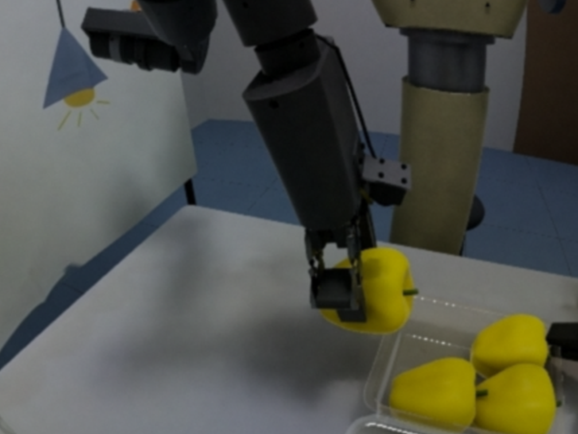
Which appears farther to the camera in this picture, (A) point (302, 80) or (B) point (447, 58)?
(B) point (447, 58)

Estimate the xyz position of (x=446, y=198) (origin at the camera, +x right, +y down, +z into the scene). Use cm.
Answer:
(27.3, -2.9, 59.7)

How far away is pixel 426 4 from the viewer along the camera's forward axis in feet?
1.416

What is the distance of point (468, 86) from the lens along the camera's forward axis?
1.648 feet

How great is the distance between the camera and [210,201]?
218.2 cm

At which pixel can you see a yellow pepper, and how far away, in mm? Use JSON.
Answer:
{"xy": [439, 395], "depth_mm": 274}

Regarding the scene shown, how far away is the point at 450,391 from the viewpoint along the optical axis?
27.2 cm

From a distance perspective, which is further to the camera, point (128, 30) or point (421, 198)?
point (421, 198)

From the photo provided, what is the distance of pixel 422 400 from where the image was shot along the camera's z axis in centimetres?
28.0

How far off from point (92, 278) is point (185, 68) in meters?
1.543

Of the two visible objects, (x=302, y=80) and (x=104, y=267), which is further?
(x=104, y=267)

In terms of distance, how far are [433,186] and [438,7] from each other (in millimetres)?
287

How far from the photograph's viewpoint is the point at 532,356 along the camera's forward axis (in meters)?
0.295

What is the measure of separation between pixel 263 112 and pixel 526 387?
1.044 ft

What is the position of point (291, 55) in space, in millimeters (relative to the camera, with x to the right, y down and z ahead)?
(4, -86, 186)

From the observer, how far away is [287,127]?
18.2cm

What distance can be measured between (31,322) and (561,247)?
267.5cm

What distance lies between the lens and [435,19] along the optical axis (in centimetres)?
43.9
